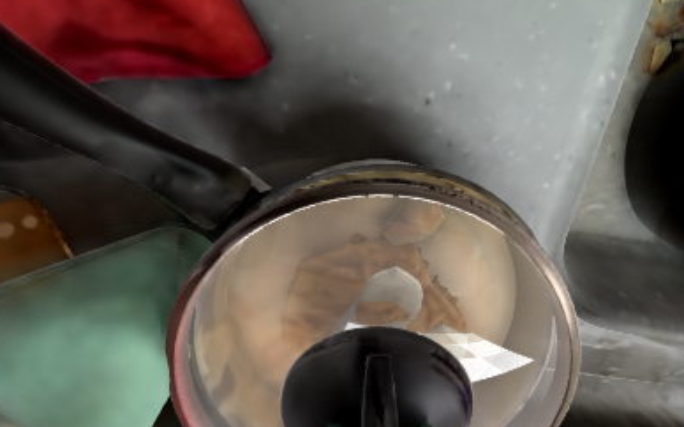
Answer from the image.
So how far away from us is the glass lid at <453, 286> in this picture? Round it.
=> 12 centimetres
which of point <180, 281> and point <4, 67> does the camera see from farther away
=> point <180, 281>
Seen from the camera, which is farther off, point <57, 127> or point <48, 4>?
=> point <48, 4>
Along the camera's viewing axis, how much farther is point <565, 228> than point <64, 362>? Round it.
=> 10 centimetres
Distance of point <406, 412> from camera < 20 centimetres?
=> yes
